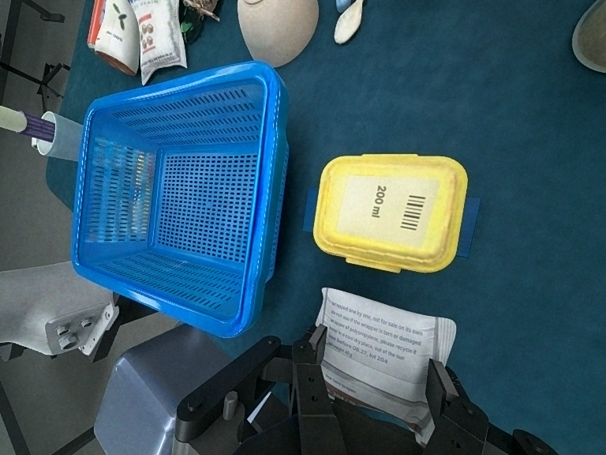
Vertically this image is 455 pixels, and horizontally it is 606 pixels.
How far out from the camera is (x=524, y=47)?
0.18 meters

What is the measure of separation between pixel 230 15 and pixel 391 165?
424 mm

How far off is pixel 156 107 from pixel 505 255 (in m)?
0.44

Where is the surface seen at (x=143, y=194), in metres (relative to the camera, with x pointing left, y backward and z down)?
(0.299, -0.351, -0.061)

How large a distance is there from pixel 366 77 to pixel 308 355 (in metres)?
0.30

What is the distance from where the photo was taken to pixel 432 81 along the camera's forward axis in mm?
210

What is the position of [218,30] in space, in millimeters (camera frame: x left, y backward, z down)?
(149, -332, -349)

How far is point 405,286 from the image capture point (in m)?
0.21

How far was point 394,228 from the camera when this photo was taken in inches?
4.85

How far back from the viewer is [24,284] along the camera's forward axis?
0.31 metres

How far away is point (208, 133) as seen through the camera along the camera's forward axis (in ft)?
0.93

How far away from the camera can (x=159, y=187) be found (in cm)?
37.0

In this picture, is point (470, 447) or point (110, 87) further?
point (110, 87)

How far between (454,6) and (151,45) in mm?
484

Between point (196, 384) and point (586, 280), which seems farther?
point (196, 384)

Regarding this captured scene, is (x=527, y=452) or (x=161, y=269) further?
(x=161, y=269)

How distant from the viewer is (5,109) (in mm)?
278
